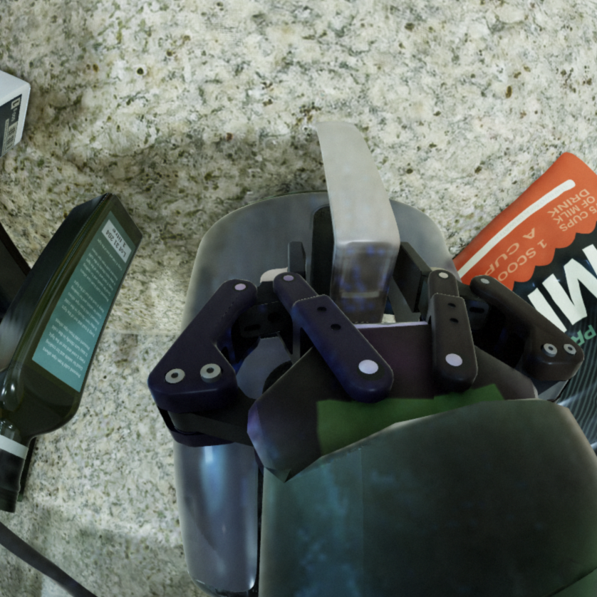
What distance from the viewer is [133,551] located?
27.7 cm

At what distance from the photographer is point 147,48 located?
0.566 feet

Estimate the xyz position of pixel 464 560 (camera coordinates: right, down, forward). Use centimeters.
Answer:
(1.9, 3.0, 2.4)

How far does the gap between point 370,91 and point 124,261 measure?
0.279 meters

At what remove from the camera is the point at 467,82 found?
0.200 m

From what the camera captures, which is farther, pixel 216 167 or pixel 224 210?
pixel 224 210

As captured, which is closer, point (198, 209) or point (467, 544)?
point (467, 544)

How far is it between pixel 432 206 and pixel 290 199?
0.161 m

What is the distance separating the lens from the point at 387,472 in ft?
0.123

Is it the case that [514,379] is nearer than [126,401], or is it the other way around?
[514,379]

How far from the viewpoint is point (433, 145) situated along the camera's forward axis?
251 millimetres

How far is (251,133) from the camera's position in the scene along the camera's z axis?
0.243 m

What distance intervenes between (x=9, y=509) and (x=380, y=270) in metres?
0.287

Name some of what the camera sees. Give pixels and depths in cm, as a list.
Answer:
- dark green oil bottle [83, 262]: 22.6 cm

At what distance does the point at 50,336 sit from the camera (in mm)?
182

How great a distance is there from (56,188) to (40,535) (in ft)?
1.592

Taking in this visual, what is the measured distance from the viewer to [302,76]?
0.205 metres

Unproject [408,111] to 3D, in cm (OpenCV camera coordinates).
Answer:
(9.7, -15.7, 22.7)
